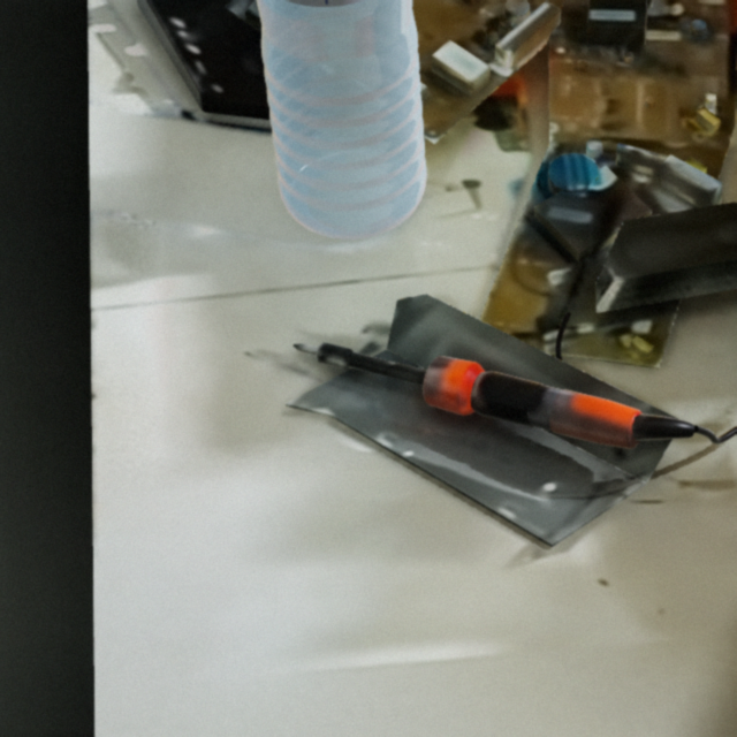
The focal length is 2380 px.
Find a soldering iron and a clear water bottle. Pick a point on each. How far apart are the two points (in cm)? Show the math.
Soldering iron: at (498, 394), depth ~ 127.1 cm
Clear water bottle: at (369, 162), depth ~ 135.1 cm
Offset across the image ~ 14.8 cm
Depth offset = 135.1 - 127.1 = 8.0 cm
Total distance = sqrt(offset across the image**2 + depth offset**2) = sqrt(14.8**2 + 8.0**2) = 16.8 cm
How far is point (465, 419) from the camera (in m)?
1.30
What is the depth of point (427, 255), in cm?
139.2
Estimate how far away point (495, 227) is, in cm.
140.4
